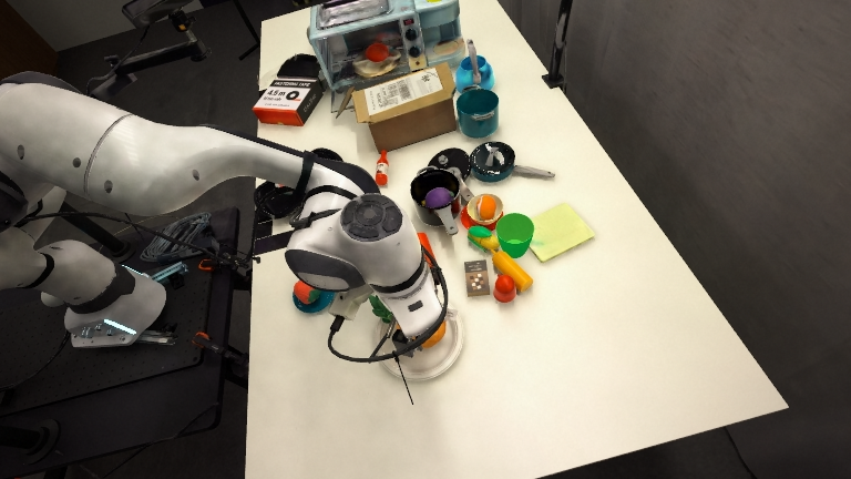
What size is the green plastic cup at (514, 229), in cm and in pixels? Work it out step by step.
Real size ≈ 9.6 cm
Edge pixels: (514, 212), (514, 258)
Size in the image = 258 - 212 = 46 px
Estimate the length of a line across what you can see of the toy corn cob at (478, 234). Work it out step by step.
Real size ≈ 7.3 cm
Edge pixels: (469, 227), (494, 249)
Size in the image = √((494 - 469)² + (249 - 227)²) = 33 px
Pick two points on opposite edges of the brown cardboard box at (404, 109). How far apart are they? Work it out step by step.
Real size ≈ 25.6 cm
Edge pixels: (356, 122), (452, 97)
Size in the image = √((452 - 356)² + (122 - 97)²) = 99 px
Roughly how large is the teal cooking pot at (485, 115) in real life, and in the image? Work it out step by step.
Real size ≈ 14.6 cm
Edge pixels: (477, 85), (477, 138)
Size in the image = 138 - 85 = 53 px
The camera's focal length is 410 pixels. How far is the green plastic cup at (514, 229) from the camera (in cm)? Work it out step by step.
Distance = focal length × real size / size in the image = 410 × 9.6 / 46 = 85.6 cm
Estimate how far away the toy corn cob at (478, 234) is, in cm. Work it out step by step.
Distance = focal length × real size / size in the image = 410 × 7.3 / 33 = 90.7 cm
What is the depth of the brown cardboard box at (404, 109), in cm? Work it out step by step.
Distance = focal length × real size / size in the image = 410 × 25.6 / 99 = 106.0 cm
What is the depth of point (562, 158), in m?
1.01
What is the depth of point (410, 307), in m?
0.55
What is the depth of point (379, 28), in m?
1.33
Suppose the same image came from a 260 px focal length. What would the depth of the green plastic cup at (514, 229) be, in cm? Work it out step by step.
Distance = focal length × real size / size in the image = 260 × 9.6 / 46 = 54.3 cm
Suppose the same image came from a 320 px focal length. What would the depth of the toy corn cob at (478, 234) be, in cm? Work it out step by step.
Distance = focal length × real size / size in the image = 320 × 7.3 / 33 = 70.8 cm
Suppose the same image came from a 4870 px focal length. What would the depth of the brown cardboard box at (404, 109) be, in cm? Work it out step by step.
Distance = focal length × real size / size in the image = 4870 × 25.6 / 99 = 1259.3 cm
